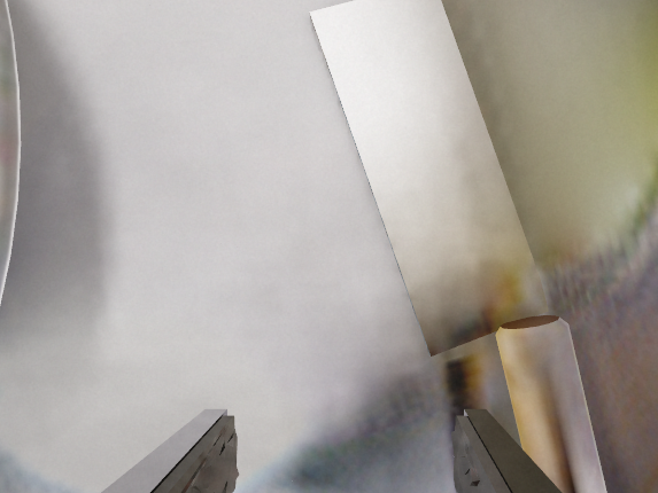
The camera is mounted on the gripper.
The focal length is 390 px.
To line the gripper up with the cleaver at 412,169, it should move two centimetres right and seven centimetres up.
Seen from the camera, the cleaver lies at a depth of sixteen centimetres.
For a straight-on approach to the point at 338,76, shift the end effector one centimetre left and eleven centimetres up.
Looking down the gripper's axis, the fingertips are behind the point at 338,76 by eight centimetres.
